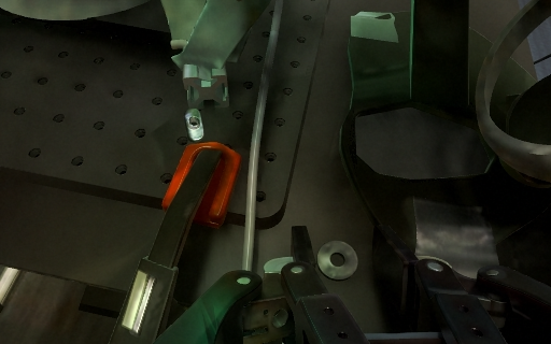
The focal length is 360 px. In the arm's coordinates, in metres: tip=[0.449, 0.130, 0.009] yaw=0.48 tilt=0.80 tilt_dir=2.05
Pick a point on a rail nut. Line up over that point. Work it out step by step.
Rail nut: pixel (195, 133)
Spot straight below the gripper: (333, 255)
Error right in the picture ≈ -0.072 m
Error up in the picture ≈ 0.067 m
Picture right, in the arm's axes = (cos(yaw), sin(yaw)) = (cos(0.48), sin(0.48)) = (0.887, 0.462)
Picture up, in the arm's axes = (-sin(yaw), cos(yaw)) = (-0.462, 0.887)
Move = error right * picture right + error up * picture up = -0.072 * (0.887, 0.462) + 0.067 * (-0.462, 0.887) = (-0.095, 0.026) m
Goal = tip + move = (0.449, 0.130) + (-0.095, 0.026) = (0.354, 0.156) m
Length of the move = sqrt((-0.095)^2 + 0.026^2) = 0.098 m
Lined up to begin with (within 0.02 m)? 0.098 >= 0.02, so no
